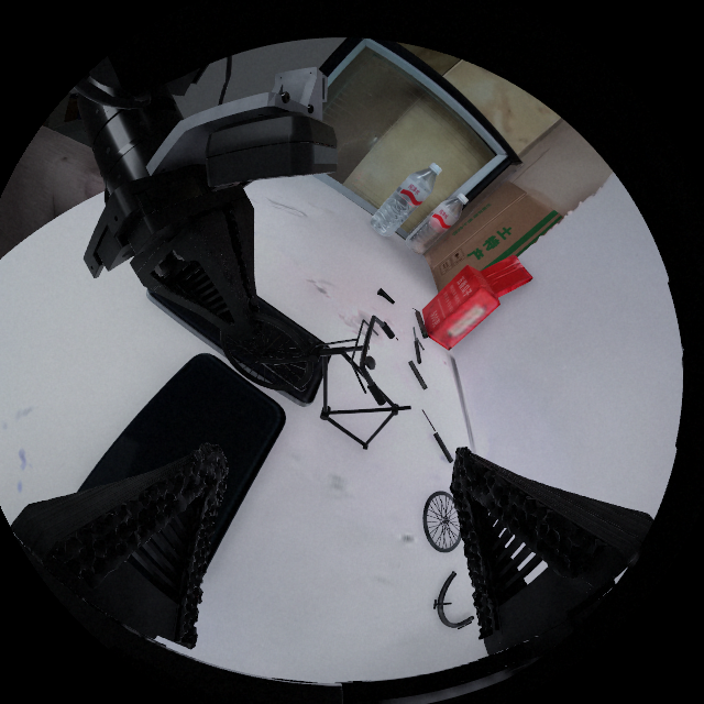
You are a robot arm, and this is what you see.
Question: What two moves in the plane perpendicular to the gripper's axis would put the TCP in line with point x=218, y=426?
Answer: Left 0.075 meters / down 0.020 meters.

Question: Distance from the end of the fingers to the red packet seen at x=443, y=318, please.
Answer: 0.369 meters.

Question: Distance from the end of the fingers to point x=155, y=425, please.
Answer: 0.110 meters.

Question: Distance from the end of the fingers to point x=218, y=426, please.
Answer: 0.092 meters.

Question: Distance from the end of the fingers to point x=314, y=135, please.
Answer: 0.115 meters.

